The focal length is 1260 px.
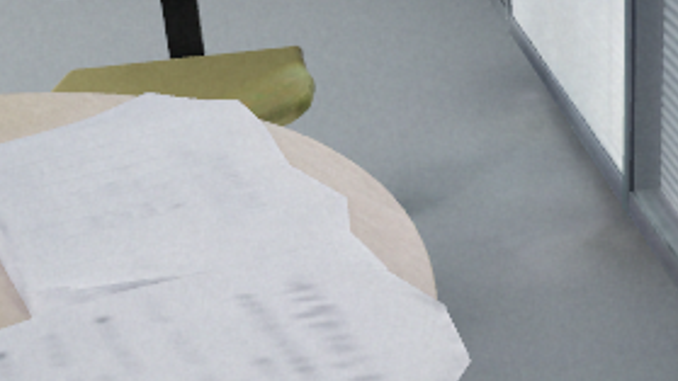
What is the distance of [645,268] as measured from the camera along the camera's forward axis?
7.420 feet

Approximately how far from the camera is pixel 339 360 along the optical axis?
70.9 cm

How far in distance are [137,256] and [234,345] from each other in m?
0.147

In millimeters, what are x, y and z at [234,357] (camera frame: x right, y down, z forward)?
(-60, 96, 721)

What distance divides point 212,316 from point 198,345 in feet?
0.099

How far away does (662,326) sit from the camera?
208.7 centimetres

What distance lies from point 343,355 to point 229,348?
0.224 ft

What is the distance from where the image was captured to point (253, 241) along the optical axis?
2.799 ft

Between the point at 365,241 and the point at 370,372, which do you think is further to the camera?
the point at 365,241

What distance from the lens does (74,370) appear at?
727mm

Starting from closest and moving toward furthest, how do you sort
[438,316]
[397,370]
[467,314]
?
[397,370] → [438,316] → [467,314]

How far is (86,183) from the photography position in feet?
3.181

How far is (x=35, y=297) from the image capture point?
816mm

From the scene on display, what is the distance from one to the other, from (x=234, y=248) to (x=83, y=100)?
0.357 metres

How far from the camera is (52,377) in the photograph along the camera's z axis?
723mm

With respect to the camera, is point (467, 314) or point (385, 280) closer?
point (385, 280)

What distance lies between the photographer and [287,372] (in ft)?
2.307

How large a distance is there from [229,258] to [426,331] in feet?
0.547

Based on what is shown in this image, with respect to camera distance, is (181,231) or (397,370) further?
(181,231)

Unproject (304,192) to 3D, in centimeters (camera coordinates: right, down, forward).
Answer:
(-2.5, 0.2, 91.4)

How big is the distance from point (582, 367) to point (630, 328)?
0.141 metres

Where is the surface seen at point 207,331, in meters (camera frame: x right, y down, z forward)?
(-0.078, 0.084, 0.748)

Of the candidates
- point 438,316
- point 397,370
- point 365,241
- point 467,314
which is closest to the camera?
point 397,370
